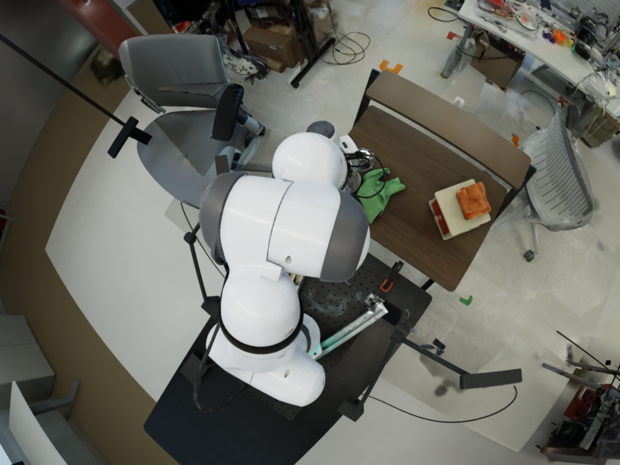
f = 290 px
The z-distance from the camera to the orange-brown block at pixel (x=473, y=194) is 0.77 m.
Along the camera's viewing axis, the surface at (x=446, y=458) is 1.36 m out.
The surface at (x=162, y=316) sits 1.84 m from the camera.
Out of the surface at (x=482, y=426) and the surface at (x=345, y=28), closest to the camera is the surface at (x=482, y=426).
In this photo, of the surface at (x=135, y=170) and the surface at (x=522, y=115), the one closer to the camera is the surface at (x=522, y=115).
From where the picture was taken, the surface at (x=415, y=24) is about 1.85 m away.
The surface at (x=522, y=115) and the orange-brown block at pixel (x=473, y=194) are 1.51 m apart.
